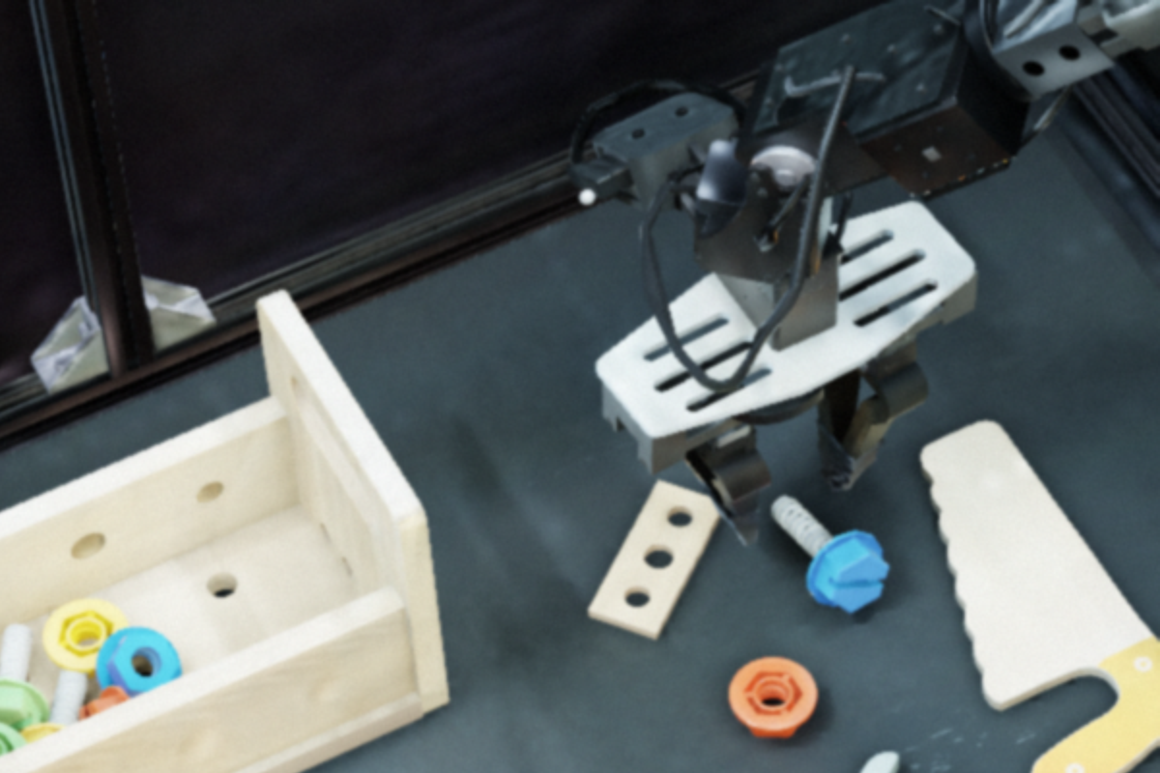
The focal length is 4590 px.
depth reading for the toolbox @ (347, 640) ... 6 feet
